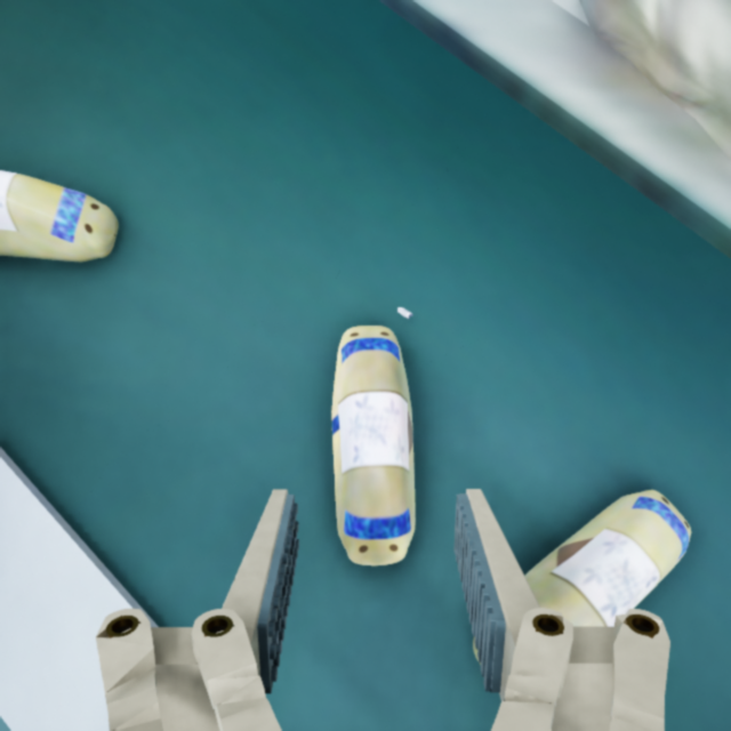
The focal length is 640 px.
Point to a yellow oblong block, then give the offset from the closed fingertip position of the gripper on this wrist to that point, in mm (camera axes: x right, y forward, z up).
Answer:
(382, 427), offset (2, 28, 24)

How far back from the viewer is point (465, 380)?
26.2cm

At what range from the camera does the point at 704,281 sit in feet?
0.919

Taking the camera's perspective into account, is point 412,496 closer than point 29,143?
Yes

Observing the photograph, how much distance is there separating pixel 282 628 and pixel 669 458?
0.577 feet

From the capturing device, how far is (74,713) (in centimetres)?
20.9

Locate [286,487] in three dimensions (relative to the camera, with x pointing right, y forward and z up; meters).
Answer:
(-0.031, 0.245, -0.047)

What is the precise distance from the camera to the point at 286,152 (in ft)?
0.976

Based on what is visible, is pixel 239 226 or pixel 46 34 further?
pixel 46 34

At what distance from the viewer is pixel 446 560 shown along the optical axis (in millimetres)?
238

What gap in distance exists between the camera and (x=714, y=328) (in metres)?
0.273

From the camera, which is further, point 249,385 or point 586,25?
point 586,25

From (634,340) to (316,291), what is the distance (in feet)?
0.449

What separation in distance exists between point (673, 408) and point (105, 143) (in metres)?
0.278

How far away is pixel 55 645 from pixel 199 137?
0.221 m

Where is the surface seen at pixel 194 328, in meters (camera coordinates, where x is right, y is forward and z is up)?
(-0.072, 0.267, 0.016)

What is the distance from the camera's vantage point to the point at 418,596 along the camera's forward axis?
9.18 inches

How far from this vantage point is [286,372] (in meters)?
0.261
